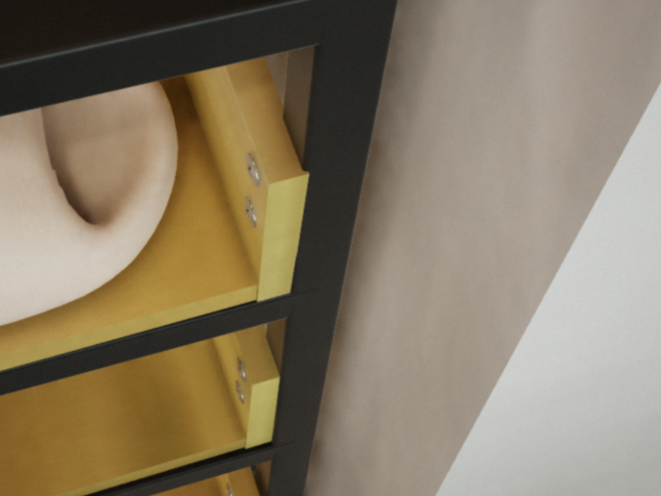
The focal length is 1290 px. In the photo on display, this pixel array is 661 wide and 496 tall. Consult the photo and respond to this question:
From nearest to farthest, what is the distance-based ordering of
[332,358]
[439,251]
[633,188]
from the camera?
[633,188] < [439,251] < [332,358]

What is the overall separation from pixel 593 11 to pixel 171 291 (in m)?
0.253

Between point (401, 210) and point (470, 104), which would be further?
point (401, 210)

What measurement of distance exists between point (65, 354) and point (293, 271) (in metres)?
0.094

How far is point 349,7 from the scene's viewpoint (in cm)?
36.2

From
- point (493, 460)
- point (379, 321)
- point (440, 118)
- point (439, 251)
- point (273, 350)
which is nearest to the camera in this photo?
point (440, 118)

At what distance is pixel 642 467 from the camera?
2.107ft

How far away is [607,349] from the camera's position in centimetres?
43.2

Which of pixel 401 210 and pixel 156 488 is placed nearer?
pixel 401 210

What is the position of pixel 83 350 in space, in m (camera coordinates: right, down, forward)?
(-0.096, 0.040, 0.502)

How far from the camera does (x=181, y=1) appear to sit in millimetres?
348

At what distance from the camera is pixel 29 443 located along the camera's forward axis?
2.161 ft

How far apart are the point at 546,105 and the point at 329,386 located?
40.1 centimetres

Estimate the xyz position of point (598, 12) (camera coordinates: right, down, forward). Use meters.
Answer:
(0.059, -0.052, 0.287)

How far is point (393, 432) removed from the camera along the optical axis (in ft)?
1.925

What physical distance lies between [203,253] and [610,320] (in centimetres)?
17.4

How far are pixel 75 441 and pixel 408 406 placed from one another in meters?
0.203

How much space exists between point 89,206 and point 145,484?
0.228m

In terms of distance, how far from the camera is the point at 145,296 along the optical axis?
1.634 feet

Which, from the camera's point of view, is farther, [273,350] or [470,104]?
[273,350]

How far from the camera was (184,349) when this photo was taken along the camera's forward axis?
689 mm

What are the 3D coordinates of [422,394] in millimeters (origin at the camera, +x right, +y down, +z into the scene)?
(37, 59, 520)

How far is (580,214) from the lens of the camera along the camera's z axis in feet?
1.064
